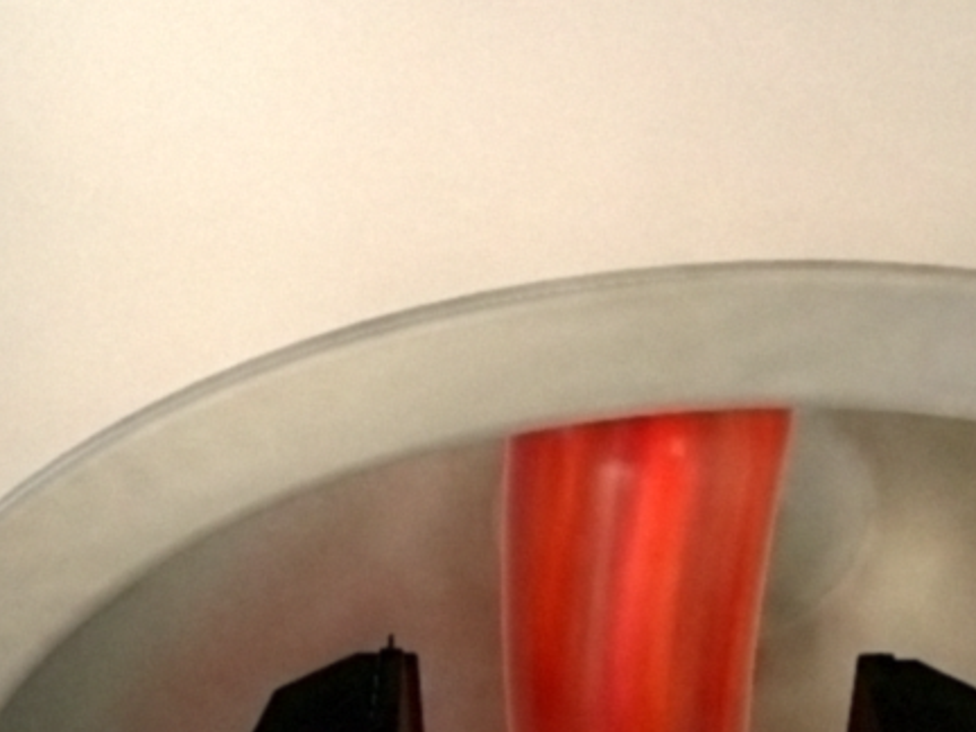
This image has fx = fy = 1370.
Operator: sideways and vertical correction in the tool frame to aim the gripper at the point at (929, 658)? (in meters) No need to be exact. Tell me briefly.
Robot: Move the gripper 0.04 metres right and 0.03 metres down.
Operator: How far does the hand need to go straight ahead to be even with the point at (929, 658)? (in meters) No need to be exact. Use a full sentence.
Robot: Along the gripper's pointing direction, the point at (929, 658) lies ahead of the fingertips by 0.04 metres.
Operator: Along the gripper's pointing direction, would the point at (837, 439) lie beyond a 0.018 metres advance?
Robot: Yes.
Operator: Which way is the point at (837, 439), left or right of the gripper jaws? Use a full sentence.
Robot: To line up with the point at (837, 439), the gripper must shift right.
